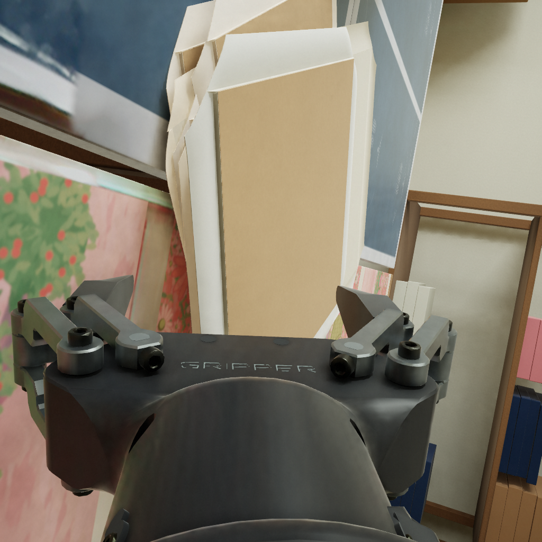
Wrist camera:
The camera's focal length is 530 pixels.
So is the spot at (x=95, y=159) left of the fingers, or right of them?
Left.
So is the spot at (x=188, y=214) left of the fingers, or right of them?
Left.
So is the spot at (x=295, y=252) left of the fingers, or right of them?
Right.
